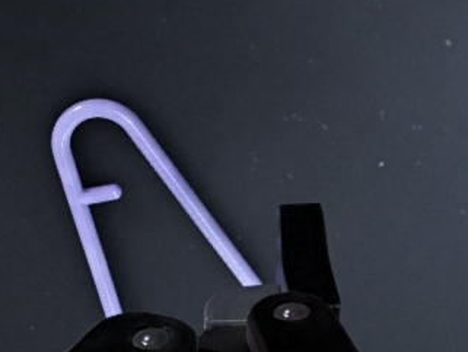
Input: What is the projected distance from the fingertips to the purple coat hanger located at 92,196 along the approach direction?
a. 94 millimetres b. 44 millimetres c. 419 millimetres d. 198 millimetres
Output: d. 198 millimetres
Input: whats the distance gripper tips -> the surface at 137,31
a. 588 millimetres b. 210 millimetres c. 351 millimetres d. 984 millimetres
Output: b. 210 millimetres
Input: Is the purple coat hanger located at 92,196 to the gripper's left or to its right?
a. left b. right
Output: a. left
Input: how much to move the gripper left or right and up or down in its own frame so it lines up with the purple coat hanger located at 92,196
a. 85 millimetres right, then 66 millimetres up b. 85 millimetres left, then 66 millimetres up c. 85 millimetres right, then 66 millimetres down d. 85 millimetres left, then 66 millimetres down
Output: d. 85 millimetres left, then 66 millimetres down
